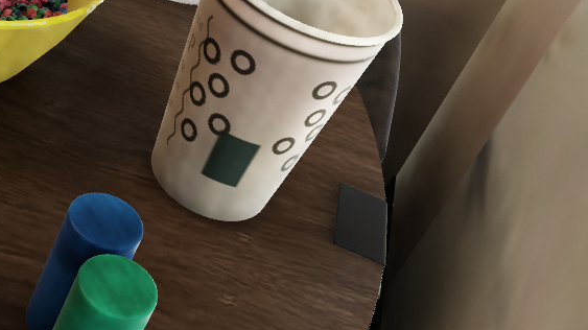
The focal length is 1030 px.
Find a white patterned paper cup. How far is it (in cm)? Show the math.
Position in the image: (233, 154)
Edges: (192, 23), (324, 125)
Span in the image = sqrt((324 - 192)^2 + (125 - 23)^2) = 167 px
True span ≈ 7.6 cm
Depth = focal length * true span / span in the image = 1030 * 7.6 / 167 = 46.9 cm
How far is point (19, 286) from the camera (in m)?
0.415
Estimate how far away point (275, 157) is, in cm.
47.0
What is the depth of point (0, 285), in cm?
41.2
